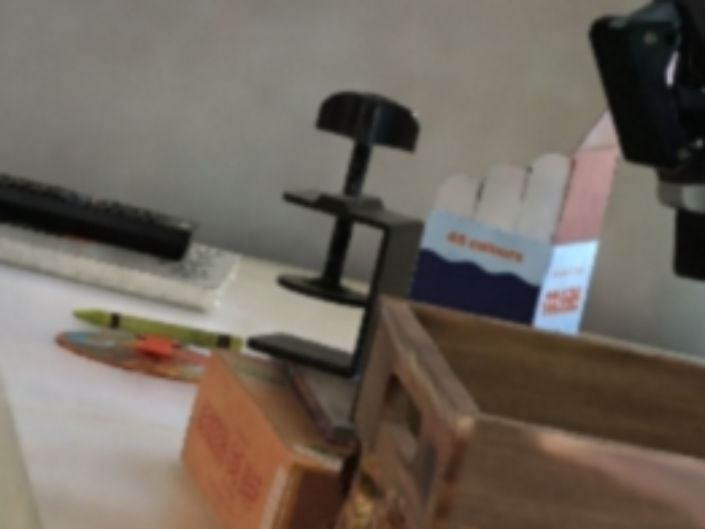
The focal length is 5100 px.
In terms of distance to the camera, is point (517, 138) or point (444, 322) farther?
point (517, 138)

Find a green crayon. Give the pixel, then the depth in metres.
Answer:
(114, 319), 2.578 metres

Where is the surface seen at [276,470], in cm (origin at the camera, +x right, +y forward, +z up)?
(-3.0, 203.1, -8.2)

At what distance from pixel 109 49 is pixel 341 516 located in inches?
41.65

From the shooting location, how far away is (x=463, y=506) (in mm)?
1800

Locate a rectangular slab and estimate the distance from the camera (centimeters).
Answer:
(82,257), 270.8 centimeters

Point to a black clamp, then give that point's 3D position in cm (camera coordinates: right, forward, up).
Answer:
[355,117], at (0.1, 219.3, 6.3)

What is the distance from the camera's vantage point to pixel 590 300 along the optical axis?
3.018m

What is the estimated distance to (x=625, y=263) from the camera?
3.017m

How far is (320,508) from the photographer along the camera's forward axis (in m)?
2.008

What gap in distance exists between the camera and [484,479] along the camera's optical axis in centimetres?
179.9

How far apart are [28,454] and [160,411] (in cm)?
20.0

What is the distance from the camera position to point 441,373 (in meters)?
1.853

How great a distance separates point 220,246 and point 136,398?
600mm

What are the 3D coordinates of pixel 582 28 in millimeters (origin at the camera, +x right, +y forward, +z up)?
(135, 2991, 139)

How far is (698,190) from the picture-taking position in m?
1.923

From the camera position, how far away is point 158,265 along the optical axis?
2.739m

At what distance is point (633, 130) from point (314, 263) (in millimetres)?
1091
